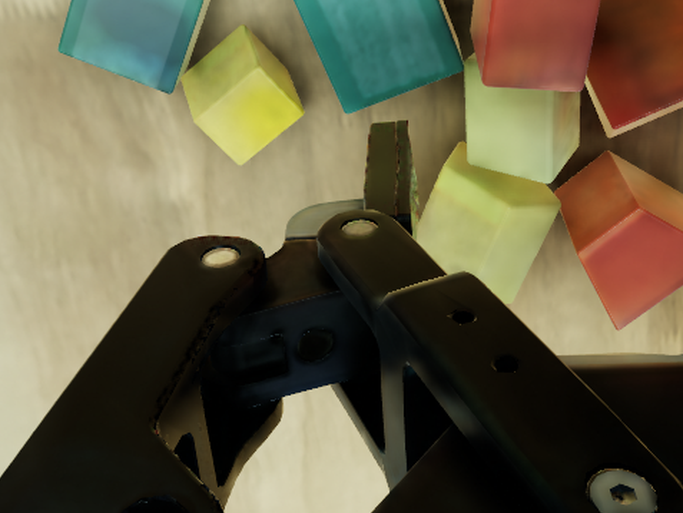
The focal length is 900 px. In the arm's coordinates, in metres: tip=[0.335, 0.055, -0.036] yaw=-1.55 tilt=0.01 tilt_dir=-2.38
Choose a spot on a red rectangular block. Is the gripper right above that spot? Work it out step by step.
Red rectangular block: at (524, 19)
Going straight down, the gripper lands at: (511, 50)
Offset right in the image ≈ 0.003 m
Offset up in the image ≈ 0.009 m
Image right, in the arm's axes = (cos(yaw), sin(yaw)) = (cos(-1.55), sin(-1.55)) = (0.021, -1.000)
Image up, in the arm's axes = (-sin(yaw), cos(yaw)) = (1.000, 0.021)
Move = offset right × image right + offset up × image up = 0.003 × (0.021, -1.000) + 0.009 × (1.000, 0.021) = (0.009, -0.003) m
New position = tip + move = (0.335, 0.055) + (0.009, -0.003) = (0.344, 0.052) m
Length of the move = √(0.009² + (-0.003)²) = 0.009 m
Lined up (within 0.02 m)? 0.009 < 0.02, so yes
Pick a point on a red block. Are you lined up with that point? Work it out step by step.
Red block: at (645, 252)
Going straight down, the gripper lands at: (511, 50)
Offset right in the image ≈ 0.044 m
Offset up in the image ≈ -0.070 m
Image right, in the arm's axes = (cos(yaw), sin(yaw)) = (cos(-1.55), sin(-1.55)) = (0.021, -1.000)
Image up, in the arm's axes = (-sin(yaw), cos(yaw)) = (1.000, 0.021)
Move = offset right × image right + offset up × image up = 0.044 × (0.021, -1.000) + (-0.070) × (1.000, 0.021) = (-0.069, -0.045) m
New position = tip + move = (0.335, 0.055) + (-0.069, -0.045) = (0.266, 0.010) m
Length of the move = √((-0.069)² + (-0.045)²) = 0.082 m
Lined up (within 0.02 m)? 0.082 ≥ 0.02, so no
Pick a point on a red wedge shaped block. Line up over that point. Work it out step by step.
Red wedge shaped block: at (675, 26)
Going straight down, the gripper lands at: (511, 50)
Offset right in the image ≈ 0.052 m
Offset up in the image ≈ -0.006 m, ignoring height (the point only appears above the landing spot because of the viewpoint)
Image right, in the arm's axes = (cos(yaw), sin(yaw)) = (cos(-1.55), sin(-1.55)) = (0.021, -1.000)
Image up, in the arm's axes = (-sin(yaw), cos(yaw)) = (1.000, 0.021)
Move = offset right × image right + offset up × image up = 0.052 × (0.021, -1.000) + (-0.006) × (1.000, 0.021) = (-0.005, -0.052) m
New position = tip + move = (0.335, 0.055) + (-0.005, -0.052) = (0.330, 0.003) m
Length of the move = √((-0.005)² + (-0.052)²) = 0.052 m
Lined up to begin with (within 0.02 m)? 0.052 ≥ 0.02, so no
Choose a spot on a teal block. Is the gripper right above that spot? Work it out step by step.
Teal block: at (159, 20)
Going straight down, the gripper lands at: (511, 50)
Offset right in the image ≈ -0.095 m
Offset up in the image ≈ 0.004 m
Image right, in the arm's axes = (cos(yaw), sin(yaw)) = (cos(-1.55), sin(-1.55)) = (0.021, -1.000)
Image up, in the arm's axes = (-sin(yaw), cos(yaw)) = (1.000, 0.021)
Move = offset right × image right + offset up × image up = -0.095 × (0.021, -1.000) + 0.004 × (1.000, 0.021) = (0.002, 0.095) m
New position = tip + move = (0.335, 0.055) + (0.002, 0.095) = (0.337, 0.150) m
Length of the move = √(0.002² + 0.095²) = 0.095 m
Lined up (within 0.02 m)? 0.095 ≥ 0.02, so no
